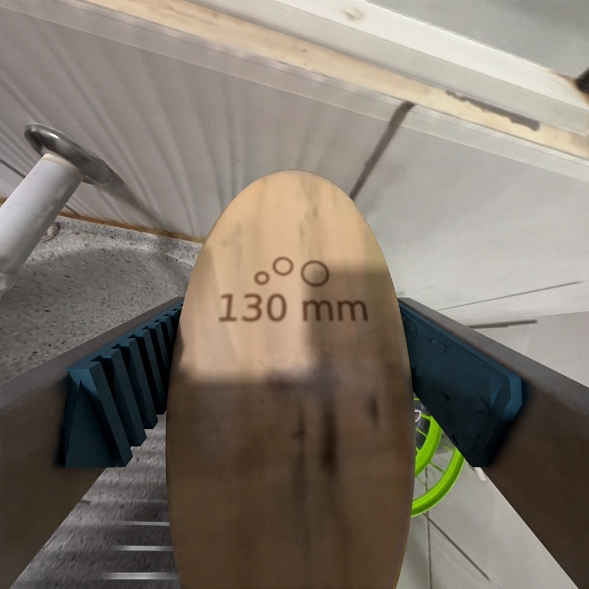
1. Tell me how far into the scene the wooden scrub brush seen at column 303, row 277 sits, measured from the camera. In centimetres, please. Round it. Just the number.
6
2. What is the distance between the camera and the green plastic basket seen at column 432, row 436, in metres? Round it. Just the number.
0.53
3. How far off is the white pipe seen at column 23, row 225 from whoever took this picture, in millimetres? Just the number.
141
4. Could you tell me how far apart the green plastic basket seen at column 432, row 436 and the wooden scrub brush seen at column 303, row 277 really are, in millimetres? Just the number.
729
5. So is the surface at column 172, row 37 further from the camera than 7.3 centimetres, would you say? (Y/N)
Y
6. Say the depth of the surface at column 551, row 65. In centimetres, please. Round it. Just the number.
11
